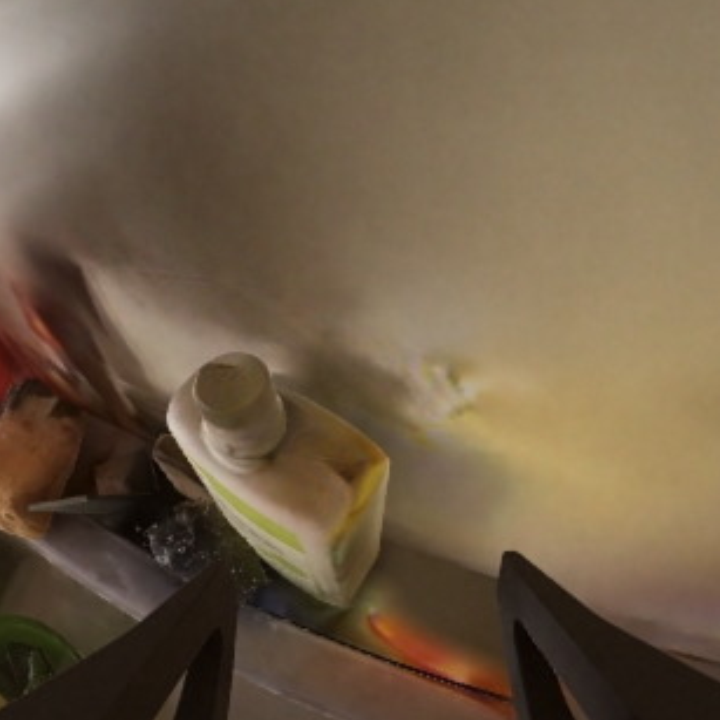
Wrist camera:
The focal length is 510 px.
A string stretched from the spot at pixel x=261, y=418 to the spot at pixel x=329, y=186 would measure 7.7 cm.
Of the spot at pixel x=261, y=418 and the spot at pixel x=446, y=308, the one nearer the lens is the spot at pixel x=446, y=308.
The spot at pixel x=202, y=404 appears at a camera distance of 15.3 cm.
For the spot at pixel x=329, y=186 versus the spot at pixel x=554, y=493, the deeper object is the spot at pixel x=554, y=493.
